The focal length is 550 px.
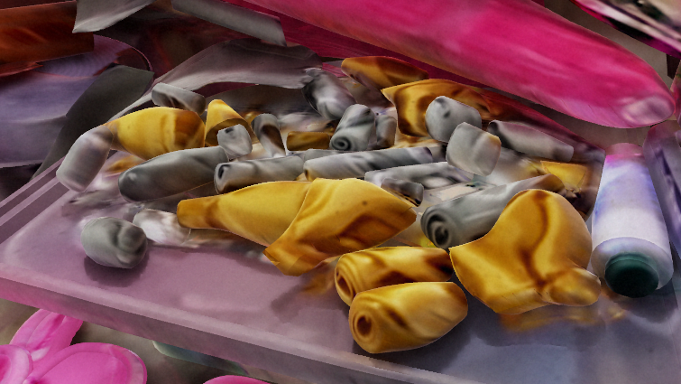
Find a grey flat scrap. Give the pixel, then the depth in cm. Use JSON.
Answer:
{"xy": [218, 61], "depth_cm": 23.0}

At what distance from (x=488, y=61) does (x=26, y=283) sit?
0.149 metres

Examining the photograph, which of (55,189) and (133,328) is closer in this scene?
(133,328)

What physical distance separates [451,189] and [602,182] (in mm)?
55

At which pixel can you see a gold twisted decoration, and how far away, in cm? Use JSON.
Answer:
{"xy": [266, 210], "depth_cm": 15.5}

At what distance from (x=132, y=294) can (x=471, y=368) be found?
0.294ft

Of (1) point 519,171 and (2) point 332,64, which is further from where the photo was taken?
(2) point 332,64

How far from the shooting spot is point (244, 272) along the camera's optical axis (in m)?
0.156

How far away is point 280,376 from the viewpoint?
213mm

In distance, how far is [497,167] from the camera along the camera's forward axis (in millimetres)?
179

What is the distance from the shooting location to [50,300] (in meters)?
0.142

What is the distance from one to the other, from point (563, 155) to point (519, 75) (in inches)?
1.22

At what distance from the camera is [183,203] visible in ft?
0.533

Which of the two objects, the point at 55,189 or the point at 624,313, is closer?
the point at 624,313

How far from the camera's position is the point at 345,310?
0.480 feet

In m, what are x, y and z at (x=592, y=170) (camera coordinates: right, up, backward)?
(0.086, 0.007, -0.183)

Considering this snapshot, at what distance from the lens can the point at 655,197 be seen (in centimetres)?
17.2

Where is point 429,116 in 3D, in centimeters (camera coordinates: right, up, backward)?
(2.9, 2.5, -17.6)

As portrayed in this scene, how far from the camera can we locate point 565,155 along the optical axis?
18.2cm

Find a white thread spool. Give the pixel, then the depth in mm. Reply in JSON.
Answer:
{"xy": [619, 209], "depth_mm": 164}
